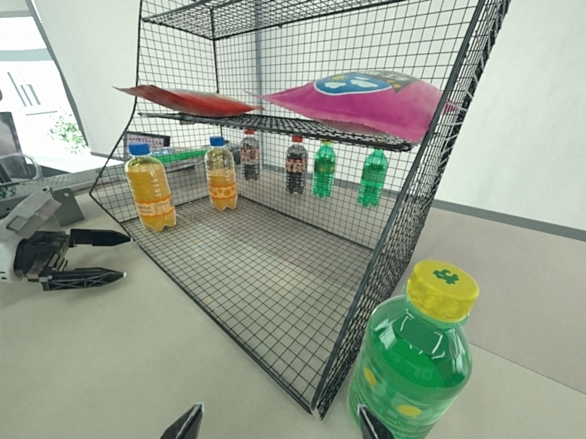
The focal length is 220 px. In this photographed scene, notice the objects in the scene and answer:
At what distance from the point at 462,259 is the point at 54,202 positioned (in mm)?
621

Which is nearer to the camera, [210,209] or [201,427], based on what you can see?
[201,427]

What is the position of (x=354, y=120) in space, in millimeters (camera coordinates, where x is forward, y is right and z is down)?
(147, 41, -66)

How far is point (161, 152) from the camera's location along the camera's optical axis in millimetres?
624

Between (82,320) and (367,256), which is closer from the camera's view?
(82,320)

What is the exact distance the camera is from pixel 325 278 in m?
0.339

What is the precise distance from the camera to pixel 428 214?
0.550 metres

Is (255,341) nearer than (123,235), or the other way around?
(255,341)

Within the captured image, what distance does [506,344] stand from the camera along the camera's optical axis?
0.253m

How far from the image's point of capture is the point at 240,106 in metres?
0.402

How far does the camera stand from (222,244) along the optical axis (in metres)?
0.407

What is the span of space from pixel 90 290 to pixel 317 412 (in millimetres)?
332

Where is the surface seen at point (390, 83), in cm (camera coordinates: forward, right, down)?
(17.9, 7.9, -11.0)

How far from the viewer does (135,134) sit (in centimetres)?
117.5

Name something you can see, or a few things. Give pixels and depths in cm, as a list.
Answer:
- magenta chip bag (340, 94): 16.9 cm
- red chip bag (174, 100): 32.4 cm
- black wire rack (406, 185): 14.2 cm
- full orange soda bottle (155, 208): 40.8 cm

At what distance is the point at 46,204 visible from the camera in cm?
27.2

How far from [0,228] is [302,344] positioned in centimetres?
35.9

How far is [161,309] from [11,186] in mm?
440
